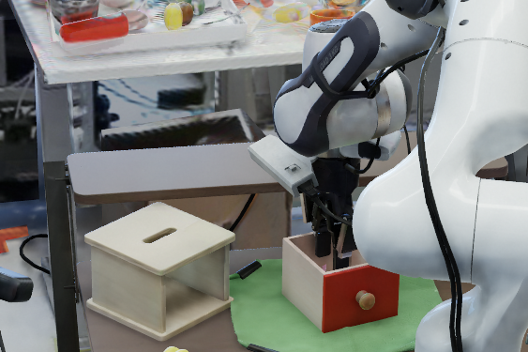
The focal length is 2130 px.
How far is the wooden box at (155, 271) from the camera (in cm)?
290.7
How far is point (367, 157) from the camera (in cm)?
282.6
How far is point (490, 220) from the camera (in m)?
2.16
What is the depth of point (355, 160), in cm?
285.9
